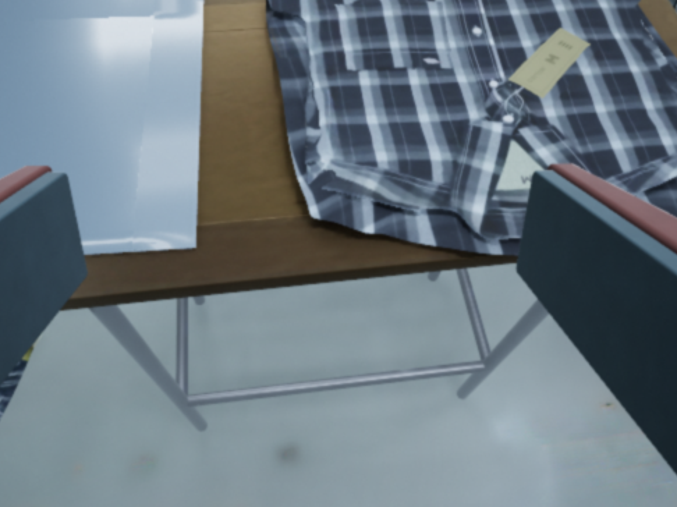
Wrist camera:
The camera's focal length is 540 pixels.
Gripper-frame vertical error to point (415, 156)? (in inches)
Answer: Shift 3.7 inches down.
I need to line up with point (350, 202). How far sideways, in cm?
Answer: For point (350, 202): 3.9 centimetres to the right.
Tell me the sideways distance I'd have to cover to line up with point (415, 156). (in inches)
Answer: 4.0 inches to the right, approximately.
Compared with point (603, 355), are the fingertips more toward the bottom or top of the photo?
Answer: The fingertips are nearer the top of the photo than point (603, 355).
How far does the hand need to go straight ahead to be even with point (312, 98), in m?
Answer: Point (312, 98) is 0.443 metres ahead.
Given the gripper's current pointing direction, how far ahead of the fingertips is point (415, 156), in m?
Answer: 0.389 metres forward.
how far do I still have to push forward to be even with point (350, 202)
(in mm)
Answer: Estimated 350 millimetres.
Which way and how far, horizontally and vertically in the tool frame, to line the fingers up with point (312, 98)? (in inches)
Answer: It's 0.3 inches to the right and 1.9 inches down.
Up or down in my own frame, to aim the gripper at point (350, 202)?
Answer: In the tool frame, pointing straight at point (350, 202) requires the gripper to move down.
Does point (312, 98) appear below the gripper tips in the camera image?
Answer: No.
